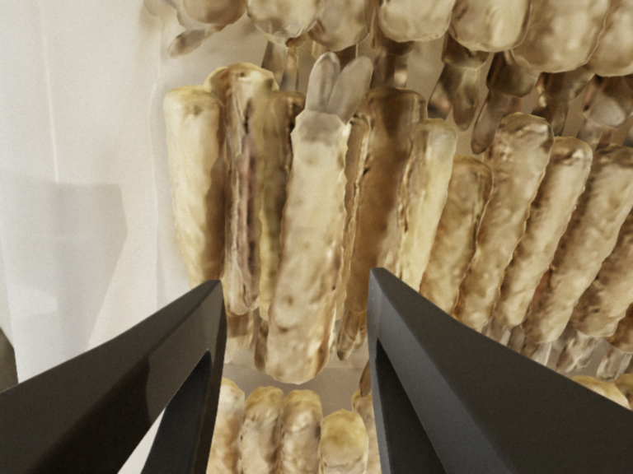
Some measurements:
1. Who's farther from the camera here, the spot at pixel (331, 138) or the spot at pixel (522, 217)?
A. the spot at pixel (331, 138) B. the spot at pixel (522, 217)
B.
2. Between the spot at pixel (234, 411) and the spot at pixel (21, 354), which is nearer the lens?
A. the spot at pixel (234, 411) B. the spot at pixel (21, 354)
B.
3. what depth is the spot at pixel (546, 177) at
A. 0.071 meters B. 0.151 meters
B.
4. I'd like the distance from the camera to the spot at pixel (257, 274).
A. 0.240 meters B. 0.101 meters C. 0.156 meters D. 0.065 meters
C.
5. Depth of the spot at pixel (212, 277) from the viewer?
A. 0.153 meters B. 0.241 meters
A.
